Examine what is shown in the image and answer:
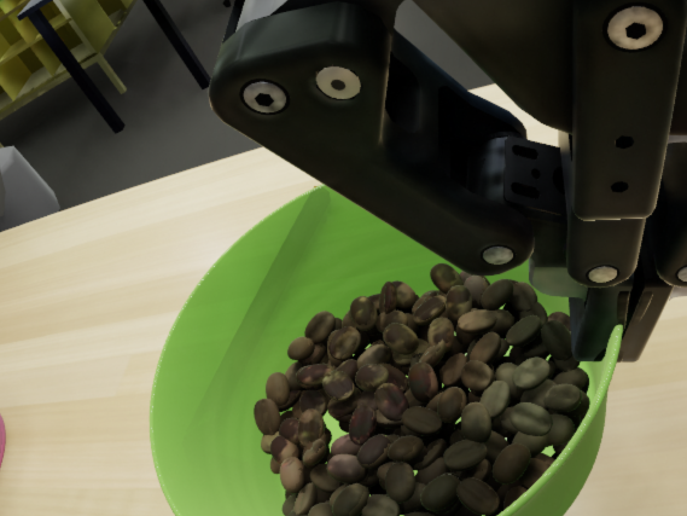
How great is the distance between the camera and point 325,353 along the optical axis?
0.225 m

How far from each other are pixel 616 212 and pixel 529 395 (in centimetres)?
9.1

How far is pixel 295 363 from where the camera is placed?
221mm

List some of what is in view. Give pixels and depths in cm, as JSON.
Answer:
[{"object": "brown bean", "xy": [291, 458], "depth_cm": 19.6}]

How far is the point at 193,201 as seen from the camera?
1.508ft

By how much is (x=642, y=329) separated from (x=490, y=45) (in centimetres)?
8.0

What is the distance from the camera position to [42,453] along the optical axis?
361 mm

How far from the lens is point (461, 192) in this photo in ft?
0.354

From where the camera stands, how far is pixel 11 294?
1.639 ft

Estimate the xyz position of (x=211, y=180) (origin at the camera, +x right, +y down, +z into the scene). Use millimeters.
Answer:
(-84, -49, 467)

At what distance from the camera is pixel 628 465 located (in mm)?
219

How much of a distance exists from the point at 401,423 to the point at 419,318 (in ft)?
0.103

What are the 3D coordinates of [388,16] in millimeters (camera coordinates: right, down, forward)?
(5, -30, 88)

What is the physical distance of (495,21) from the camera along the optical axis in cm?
7.9

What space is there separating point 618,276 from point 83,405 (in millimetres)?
322
